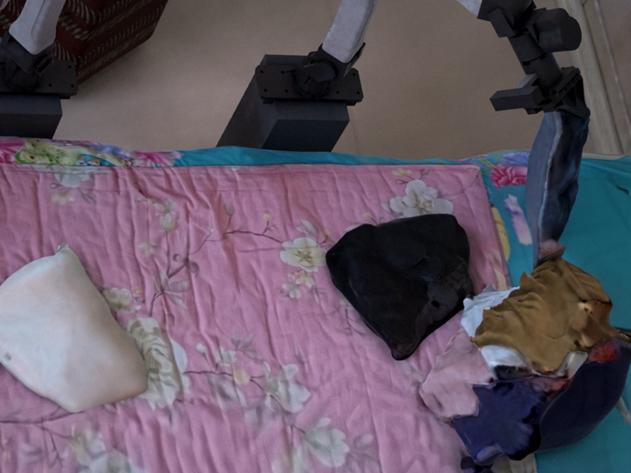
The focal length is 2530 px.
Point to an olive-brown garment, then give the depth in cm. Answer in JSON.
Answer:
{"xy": [566, 300], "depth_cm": 428.4}

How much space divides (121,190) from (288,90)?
396mm

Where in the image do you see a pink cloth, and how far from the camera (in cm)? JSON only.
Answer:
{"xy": [456, 365], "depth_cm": 424.0}

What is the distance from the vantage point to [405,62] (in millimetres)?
5370

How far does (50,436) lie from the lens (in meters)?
4.077

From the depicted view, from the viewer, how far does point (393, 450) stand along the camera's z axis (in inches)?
168.12

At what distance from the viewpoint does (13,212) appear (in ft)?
14.004

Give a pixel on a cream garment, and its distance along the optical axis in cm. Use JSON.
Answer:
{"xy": [56, 343], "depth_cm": 411.9}

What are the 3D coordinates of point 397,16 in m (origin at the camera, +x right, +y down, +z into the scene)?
(0.176, -0.473, 5.428)

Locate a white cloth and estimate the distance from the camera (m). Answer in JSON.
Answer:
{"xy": [516, 365], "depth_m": 4.179}

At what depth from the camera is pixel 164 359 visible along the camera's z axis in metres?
4.241

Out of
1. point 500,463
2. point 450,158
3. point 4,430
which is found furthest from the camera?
point 450,158

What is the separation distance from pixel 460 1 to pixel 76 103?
1109 millimetres

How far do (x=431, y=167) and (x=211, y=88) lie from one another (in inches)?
28.38

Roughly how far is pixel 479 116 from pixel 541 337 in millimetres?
1222

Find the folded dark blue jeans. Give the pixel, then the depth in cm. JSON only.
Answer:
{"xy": [548, 176], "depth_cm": 436.7}

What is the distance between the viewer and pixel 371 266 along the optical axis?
438.1 centimetres

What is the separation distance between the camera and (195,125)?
5114 mm

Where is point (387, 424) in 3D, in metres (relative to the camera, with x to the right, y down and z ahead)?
(0.123, 0.320, 4.295)

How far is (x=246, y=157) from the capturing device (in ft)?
14.840

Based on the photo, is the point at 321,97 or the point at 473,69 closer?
the point at 321,97

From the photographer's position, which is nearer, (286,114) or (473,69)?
(286,114)

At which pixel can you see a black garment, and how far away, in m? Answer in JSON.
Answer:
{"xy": [419, 271], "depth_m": 4.428}
